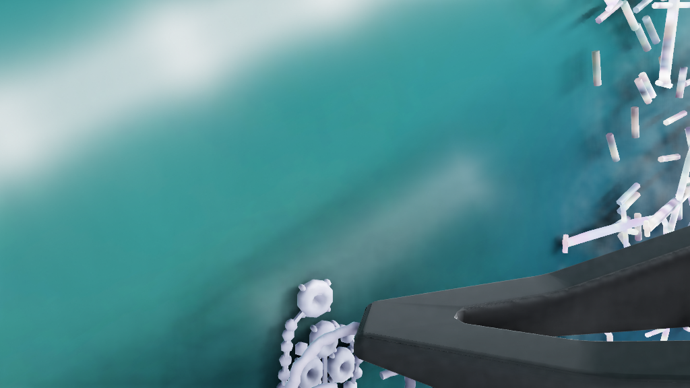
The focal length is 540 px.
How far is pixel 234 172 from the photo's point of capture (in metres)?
0.104

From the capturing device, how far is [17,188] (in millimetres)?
87

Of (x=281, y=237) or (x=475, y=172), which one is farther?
(x=475, y=172)

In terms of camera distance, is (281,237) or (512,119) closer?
(281,237)

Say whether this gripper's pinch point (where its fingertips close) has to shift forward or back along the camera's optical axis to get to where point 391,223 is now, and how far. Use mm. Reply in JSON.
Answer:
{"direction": "forward", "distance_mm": 20}

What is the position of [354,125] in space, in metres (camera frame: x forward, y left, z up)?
(0.115, -0.002, 0.014)

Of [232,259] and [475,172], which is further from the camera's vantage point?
[475,172]

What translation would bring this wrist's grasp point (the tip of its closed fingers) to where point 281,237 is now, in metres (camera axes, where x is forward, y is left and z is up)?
(0.006, 0.013, 0.037)

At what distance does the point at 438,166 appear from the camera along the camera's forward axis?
0.422 ft

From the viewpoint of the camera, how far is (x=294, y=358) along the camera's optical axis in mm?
121

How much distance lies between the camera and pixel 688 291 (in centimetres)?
9.3

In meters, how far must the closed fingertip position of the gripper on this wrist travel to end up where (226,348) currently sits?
0.029

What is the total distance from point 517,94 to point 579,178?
3.7 cm

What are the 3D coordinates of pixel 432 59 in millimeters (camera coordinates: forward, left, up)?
(121, -20, 30)

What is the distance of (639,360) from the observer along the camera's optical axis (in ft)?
0.209

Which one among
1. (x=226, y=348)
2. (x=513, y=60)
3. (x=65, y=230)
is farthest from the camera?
(x=513, y=60)

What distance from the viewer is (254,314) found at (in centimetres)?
11.3

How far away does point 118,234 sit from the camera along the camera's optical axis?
0.096 metres

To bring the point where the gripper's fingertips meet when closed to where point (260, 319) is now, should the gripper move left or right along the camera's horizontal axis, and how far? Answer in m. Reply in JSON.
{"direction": "left", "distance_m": 0.018}

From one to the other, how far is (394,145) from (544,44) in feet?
0.164

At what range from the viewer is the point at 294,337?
0.393 feet

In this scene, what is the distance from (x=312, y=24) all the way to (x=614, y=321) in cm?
7.6

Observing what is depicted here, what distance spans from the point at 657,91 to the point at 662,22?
20 millimetres

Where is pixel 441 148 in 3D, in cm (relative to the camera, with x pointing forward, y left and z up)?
(12.8, -2.3, 1.1)

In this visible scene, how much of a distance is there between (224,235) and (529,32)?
88mm

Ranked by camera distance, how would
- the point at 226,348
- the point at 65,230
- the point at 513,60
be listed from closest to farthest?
the point at 65,230 < the point at 226,348 < the point at 513,60
